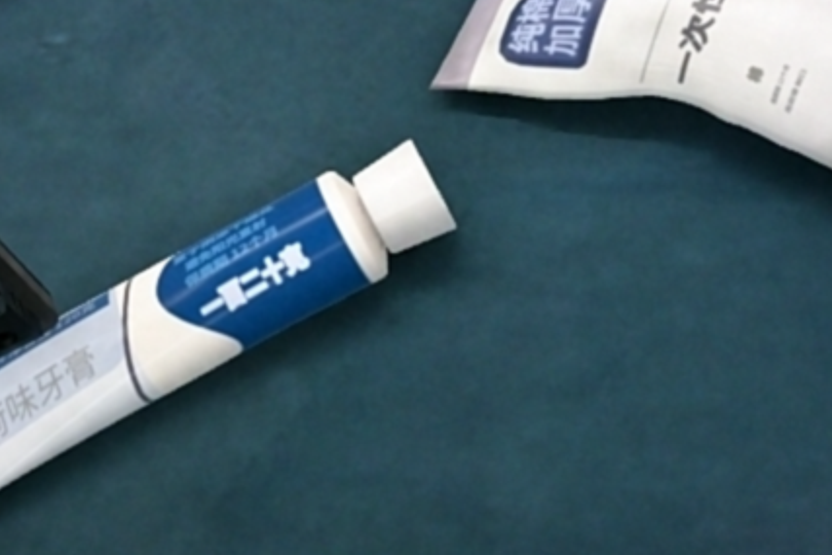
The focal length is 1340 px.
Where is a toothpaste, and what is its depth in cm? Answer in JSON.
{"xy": [22, 398], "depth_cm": 41.6}
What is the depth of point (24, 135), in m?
0.489
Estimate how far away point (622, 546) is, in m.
0.367
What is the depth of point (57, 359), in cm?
41.4
